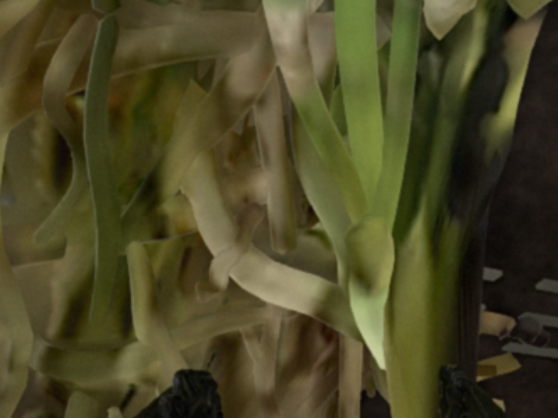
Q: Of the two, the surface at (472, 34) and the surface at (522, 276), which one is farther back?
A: The surface at (522, 276)
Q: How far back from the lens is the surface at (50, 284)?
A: 167 mm
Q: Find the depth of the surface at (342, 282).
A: 181 mm
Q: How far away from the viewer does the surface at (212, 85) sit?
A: 165 mm
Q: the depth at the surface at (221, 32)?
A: 150 mm
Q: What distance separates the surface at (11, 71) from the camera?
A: 131 mm
